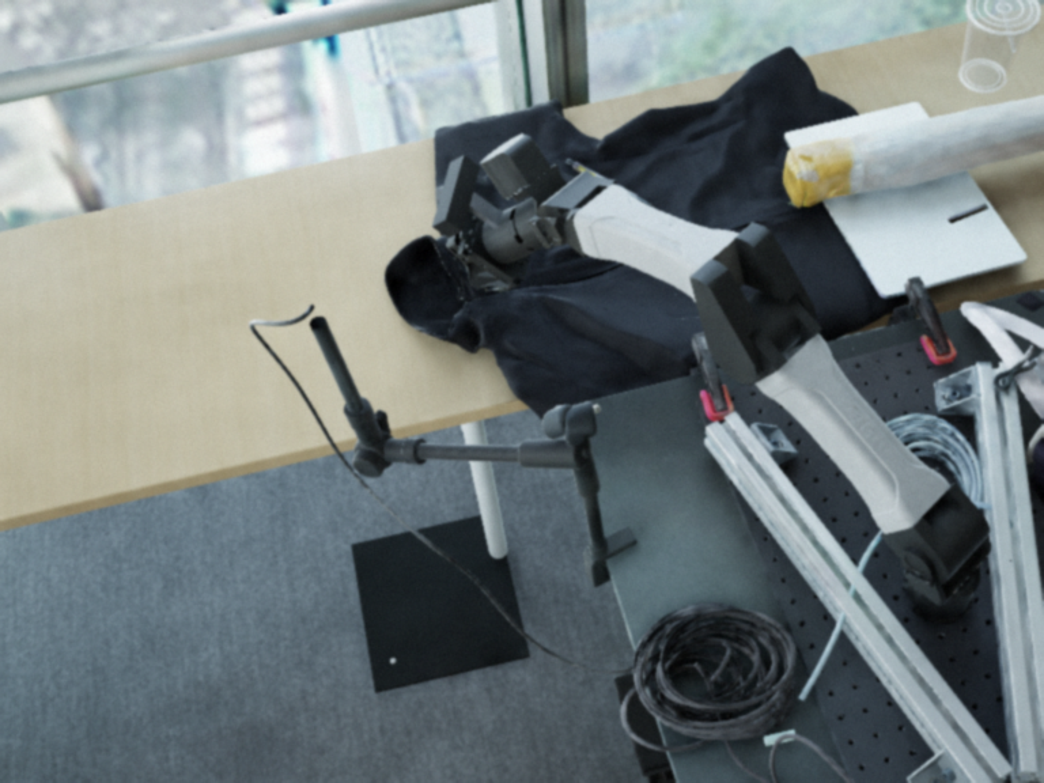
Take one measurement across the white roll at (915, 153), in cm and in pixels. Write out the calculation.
True span ≈ 7.7 cm
Endpoints: (909, 122), (922, 182)
Span in the image = √((922 − 909)² + (182 − 122)²) = 61 px
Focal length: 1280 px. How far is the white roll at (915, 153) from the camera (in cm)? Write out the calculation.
Distance from the camera = focal length × true span ÷ span in the image = 1280 × 7.7 ÷ 61 = 161.6 cm
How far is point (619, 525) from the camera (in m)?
1.40
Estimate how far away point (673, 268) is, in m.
1.24
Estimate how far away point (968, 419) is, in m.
1.42
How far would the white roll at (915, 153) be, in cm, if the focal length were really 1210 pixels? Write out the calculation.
Distance from the camera = focal length × true span ÷ span in the image = 1210 × 7.7 ÷ 61 = 152.7 cm
